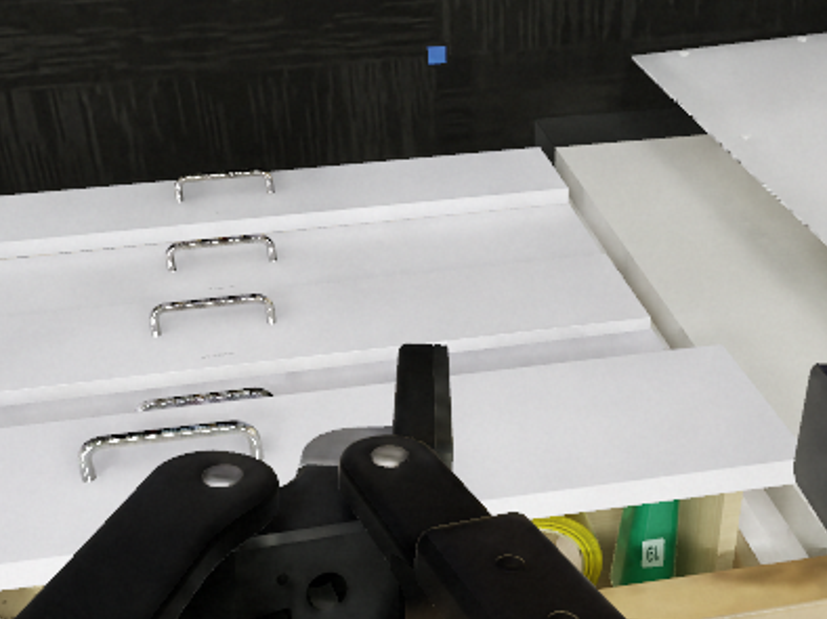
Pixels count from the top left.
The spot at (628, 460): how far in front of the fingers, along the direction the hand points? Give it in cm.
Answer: 38.4 centimetres or so.
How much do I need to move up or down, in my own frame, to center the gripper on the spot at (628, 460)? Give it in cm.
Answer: Nudge it 21.5 centimetres down.
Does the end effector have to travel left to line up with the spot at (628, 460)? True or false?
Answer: false
